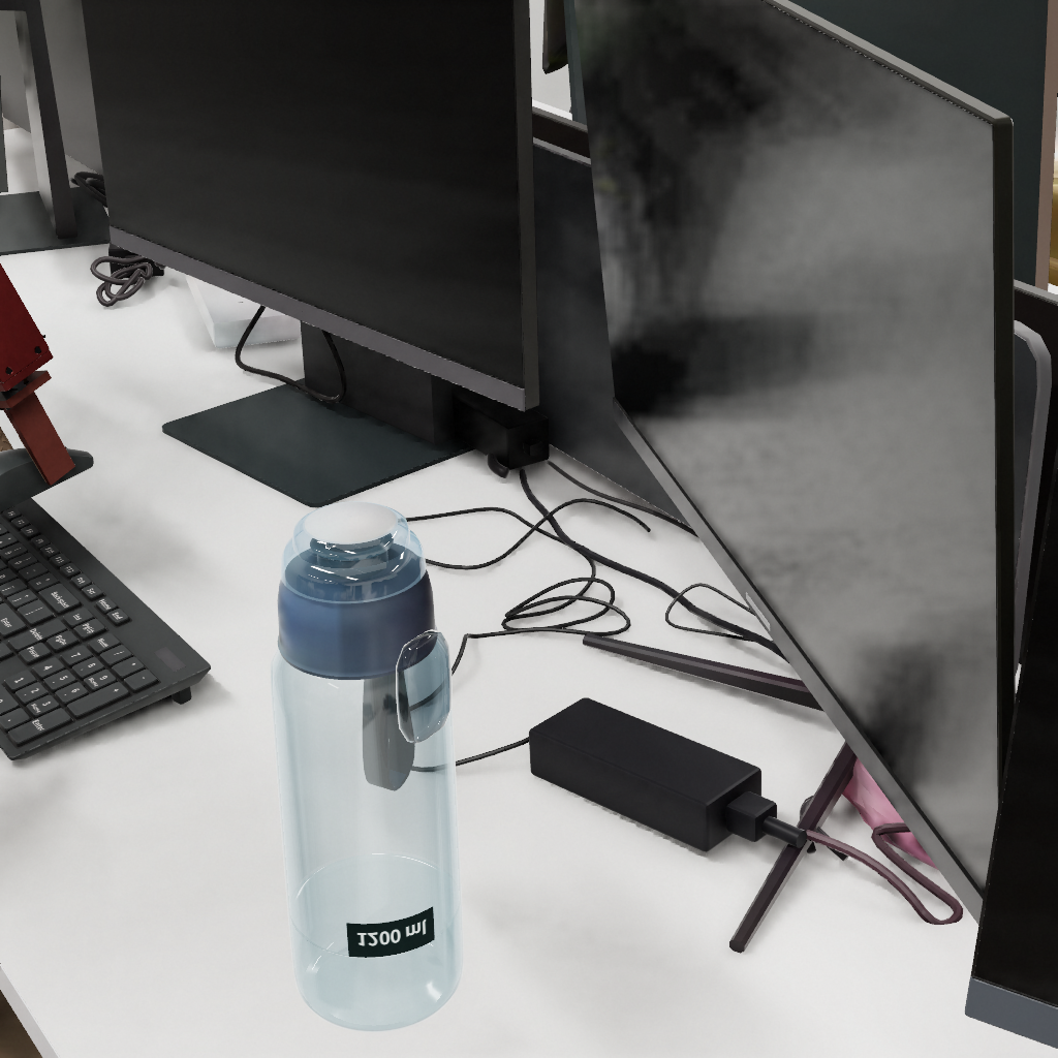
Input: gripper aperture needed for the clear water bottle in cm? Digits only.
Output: 8.4
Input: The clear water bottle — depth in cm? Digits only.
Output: 92.3
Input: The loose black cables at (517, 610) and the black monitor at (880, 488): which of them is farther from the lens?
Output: loose black cables
